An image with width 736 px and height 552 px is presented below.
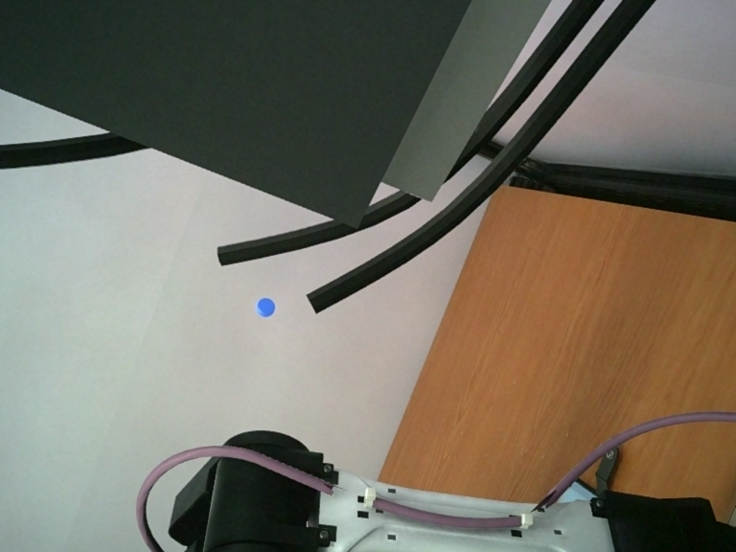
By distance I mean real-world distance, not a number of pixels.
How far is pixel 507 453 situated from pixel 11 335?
0.72 metres

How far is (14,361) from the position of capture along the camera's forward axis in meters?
1.16

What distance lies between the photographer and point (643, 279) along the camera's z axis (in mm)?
859

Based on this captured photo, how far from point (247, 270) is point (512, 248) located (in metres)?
0.40

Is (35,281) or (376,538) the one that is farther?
(35,281)

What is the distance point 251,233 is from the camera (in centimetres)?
121.5

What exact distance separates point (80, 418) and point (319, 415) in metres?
0.37

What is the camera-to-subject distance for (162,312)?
47.37 inches

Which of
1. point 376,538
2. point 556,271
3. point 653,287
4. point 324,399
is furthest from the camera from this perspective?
point 324,399

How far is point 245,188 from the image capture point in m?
1.20

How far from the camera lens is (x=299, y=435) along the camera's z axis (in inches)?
50.92

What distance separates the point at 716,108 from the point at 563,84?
577mm

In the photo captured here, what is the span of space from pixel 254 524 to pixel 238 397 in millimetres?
798

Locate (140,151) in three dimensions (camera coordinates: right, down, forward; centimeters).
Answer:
(-32.9, -17.9, 115.4)

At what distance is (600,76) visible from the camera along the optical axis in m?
0.70

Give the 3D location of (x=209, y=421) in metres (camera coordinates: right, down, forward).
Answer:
(-0.248, 0.227, 1.251)

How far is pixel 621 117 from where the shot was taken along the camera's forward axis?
32.15 inches

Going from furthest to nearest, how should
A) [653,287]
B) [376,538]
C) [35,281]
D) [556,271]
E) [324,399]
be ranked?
[324,399] > [35,281] > [556,271] > [653,287] > [376,538]

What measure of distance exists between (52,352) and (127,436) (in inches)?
6.78

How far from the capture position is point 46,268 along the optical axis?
3.775ft

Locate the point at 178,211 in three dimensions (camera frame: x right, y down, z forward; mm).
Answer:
(-280, -96, 1182)

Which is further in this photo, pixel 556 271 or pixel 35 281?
pixel 35 281

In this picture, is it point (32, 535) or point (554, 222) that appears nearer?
point (554, 222)
